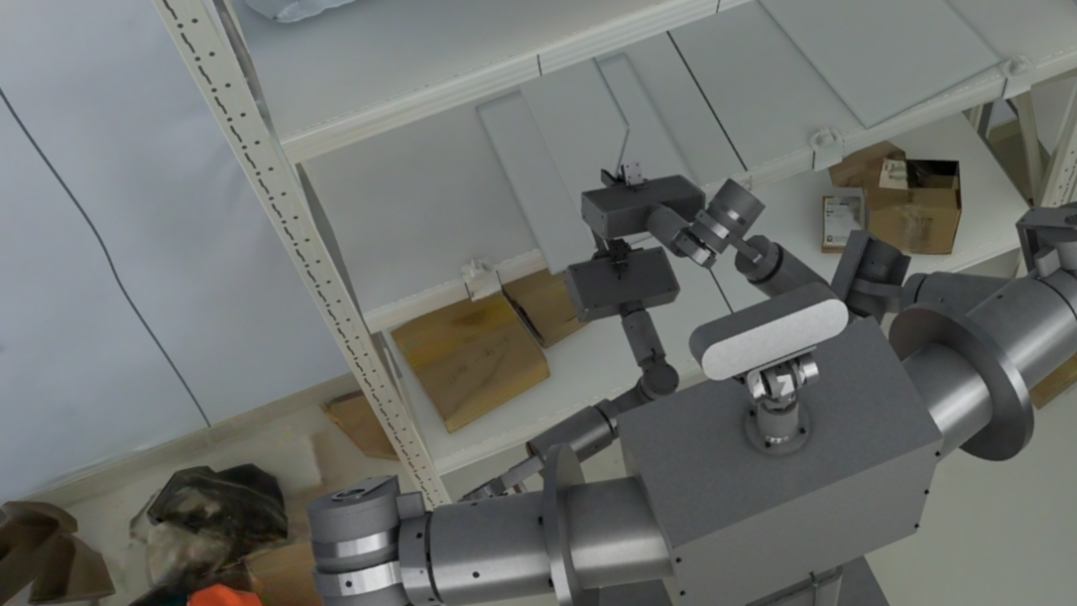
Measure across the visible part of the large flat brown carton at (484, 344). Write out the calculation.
Real size ≈ 24.6 cm
Endpoints: (418, 384), (522, 323)
Size in the image = sqrt((522 - 418)^2 + (384 - 323)^2) = 121 px
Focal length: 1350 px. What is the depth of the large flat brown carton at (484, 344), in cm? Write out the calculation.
Depth = focal length * real size / size in the image = 1350 * 24.6 / 121 = 274.5 cm
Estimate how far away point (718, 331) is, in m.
1.357
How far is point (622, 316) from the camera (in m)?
2.112
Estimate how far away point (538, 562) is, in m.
1.524
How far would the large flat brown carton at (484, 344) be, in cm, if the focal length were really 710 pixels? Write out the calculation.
Depth = focal length * real size / size in the image = 710 * 24.6 / 121 = 144.3 cm
